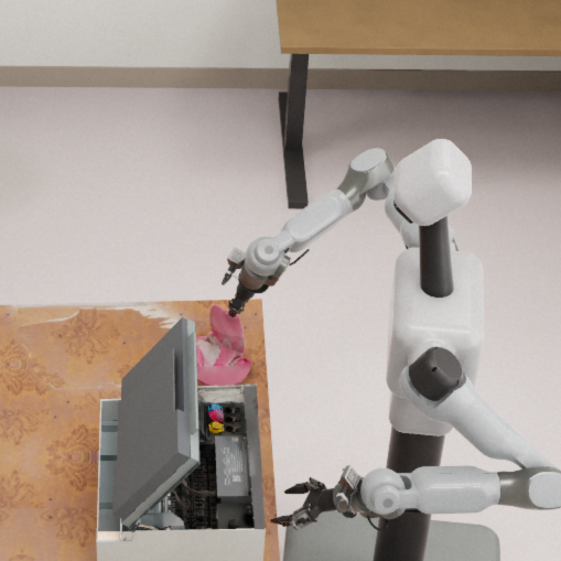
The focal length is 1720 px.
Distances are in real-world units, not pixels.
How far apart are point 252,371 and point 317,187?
183.5cm

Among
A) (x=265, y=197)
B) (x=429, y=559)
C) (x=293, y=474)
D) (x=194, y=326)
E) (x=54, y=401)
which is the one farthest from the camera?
(x=265, y=197)

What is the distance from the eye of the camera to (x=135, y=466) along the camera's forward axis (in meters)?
3.807

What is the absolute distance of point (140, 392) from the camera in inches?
155.53

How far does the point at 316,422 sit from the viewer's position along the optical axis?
17.567ft

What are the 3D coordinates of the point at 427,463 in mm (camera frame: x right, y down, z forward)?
(349, 436, 4100)

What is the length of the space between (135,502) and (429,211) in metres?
0.907

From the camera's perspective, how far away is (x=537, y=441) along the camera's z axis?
534.4 centimetres

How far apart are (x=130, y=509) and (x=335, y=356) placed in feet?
6.149

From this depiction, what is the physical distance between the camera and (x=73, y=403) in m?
4.353

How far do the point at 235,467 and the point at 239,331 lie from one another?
0.516 metres

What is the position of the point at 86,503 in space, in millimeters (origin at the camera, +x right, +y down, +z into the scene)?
(-464, 533, 4117)

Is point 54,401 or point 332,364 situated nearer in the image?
point 54,401

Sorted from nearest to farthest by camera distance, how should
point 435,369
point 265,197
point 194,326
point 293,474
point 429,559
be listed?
1. point 435,369
2. point 194,326
3. point 429,559
4. point 293,474
5. point 265,197

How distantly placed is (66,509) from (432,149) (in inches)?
49.81

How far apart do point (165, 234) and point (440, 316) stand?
2.378 metres

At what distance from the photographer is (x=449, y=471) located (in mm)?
3685

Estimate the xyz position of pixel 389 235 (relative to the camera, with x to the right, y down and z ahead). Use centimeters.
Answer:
(38.2, -15.8, 602.8)

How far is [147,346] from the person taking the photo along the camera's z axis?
4.517 metres

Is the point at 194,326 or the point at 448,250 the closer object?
the point at 448,250

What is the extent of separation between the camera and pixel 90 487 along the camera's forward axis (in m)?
4.153

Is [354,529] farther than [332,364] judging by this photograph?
No

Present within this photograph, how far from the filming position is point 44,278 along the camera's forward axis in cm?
577.5
